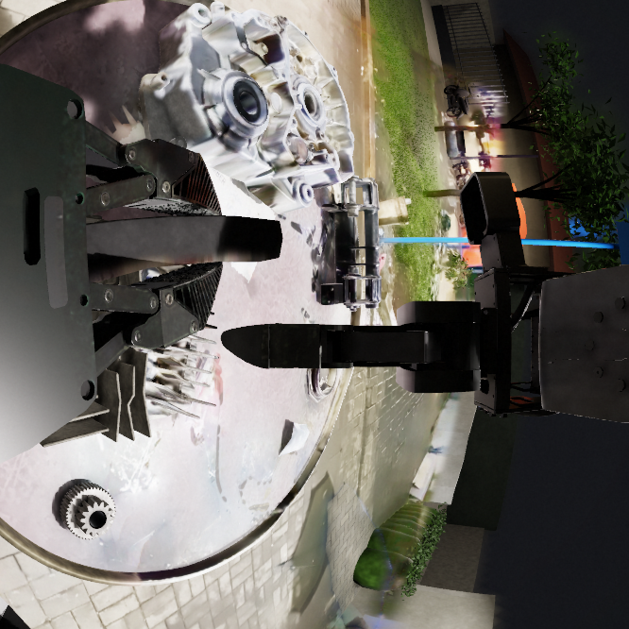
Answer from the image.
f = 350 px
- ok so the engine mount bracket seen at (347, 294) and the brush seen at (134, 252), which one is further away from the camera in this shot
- The engine mount bracket.
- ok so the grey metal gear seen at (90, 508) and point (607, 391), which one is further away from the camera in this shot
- The grey metal gear seen at (90, 508).
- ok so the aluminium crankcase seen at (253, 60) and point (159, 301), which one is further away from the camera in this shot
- The aluminium crankcase seen at (253, 60).
